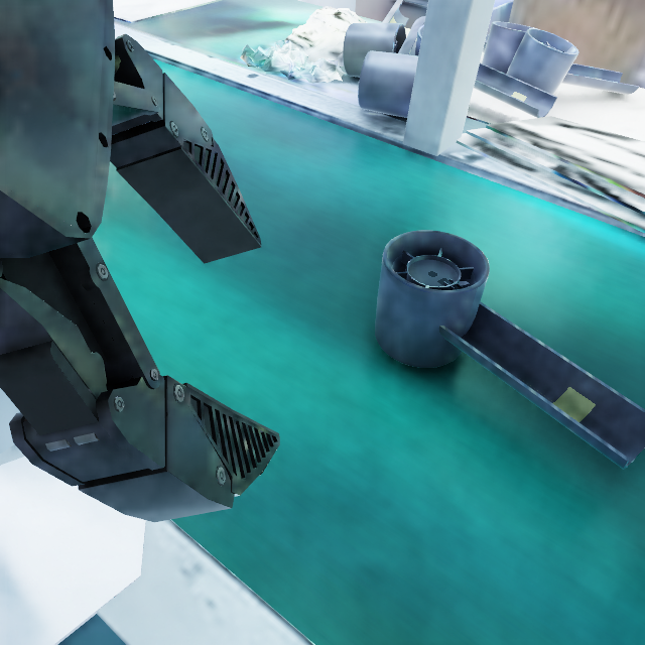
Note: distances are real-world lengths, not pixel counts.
Straight-line distance, the spot at pixel [111, 17] to the spot at pixel [23, 35]? Reply in plain English.
Looks like 3.9 cm.
Need depth of the spot at pixel [446, 262] from the camera. Reply in plain English.
Approximately 34.5 cm.
checking depth order, the spot at pixel [465, 110] or the spot at pixel [265, 459] nearer the camera? Reply in plain English.
I'd say the spot at pixel [265, 459].
So how far is the spot at pixel [465, 110] from the spot at pixel [150, 169]? Reply in plain English.
Best guess: 44.6 cm.
Tell me the distance from the camera to the spot at pixel [111, 17]. Reply in plain English.
The spot at pixel [111, 17] sits about 12.7 cm away.
The spot at pixel [150, 169] vs the spot at pixel [23, 35]: is the first one farther from the camera? Write 1 for yes and 0 for no.
1
From where this photo was taken, how far away is the spot at pixel [163, 470]? Reply in plain English.
I'd estimate 13.3 cm.
